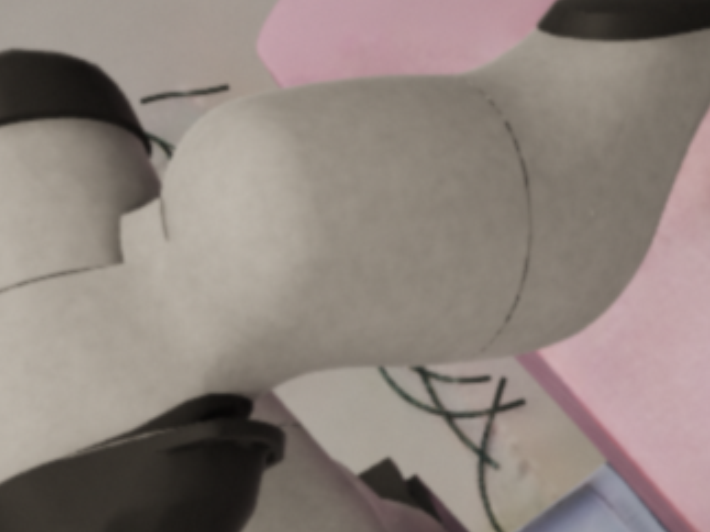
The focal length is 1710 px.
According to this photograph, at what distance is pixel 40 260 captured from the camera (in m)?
0.600

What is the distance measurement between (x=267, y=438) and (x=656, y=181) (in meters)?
0.180

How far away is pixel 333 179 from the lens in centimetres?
57.7

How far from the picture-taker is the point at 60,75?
64.1 cm

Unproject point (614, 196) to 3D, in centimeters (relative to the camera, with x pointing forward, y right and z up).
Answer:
(63.7, 9.6, 2.6)

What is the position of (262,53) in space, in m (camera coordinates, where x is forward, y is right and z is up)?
(1.461, -0.078, 0.178)

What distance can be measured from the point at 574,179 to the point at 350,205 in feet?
0.313

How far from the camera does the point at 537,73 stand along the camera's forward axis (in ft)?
2.132

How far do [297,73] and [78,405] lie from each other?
888 mm

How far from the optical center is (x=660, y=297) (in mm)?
1298

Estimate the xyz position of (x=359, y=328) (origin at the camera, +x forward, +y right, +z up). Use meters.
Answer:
(0.595, 0.002, -0.022)

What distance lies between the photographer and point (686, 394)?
4.156ft

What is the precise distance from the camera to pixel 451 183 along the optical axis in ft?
1.955

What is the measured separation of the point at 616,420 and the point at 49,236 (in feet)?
2.443

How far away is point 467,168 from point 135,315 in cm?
12.7

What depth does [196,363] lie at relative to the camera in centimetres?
59.5

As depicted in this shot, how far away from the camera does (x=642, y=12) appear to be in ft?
2.160
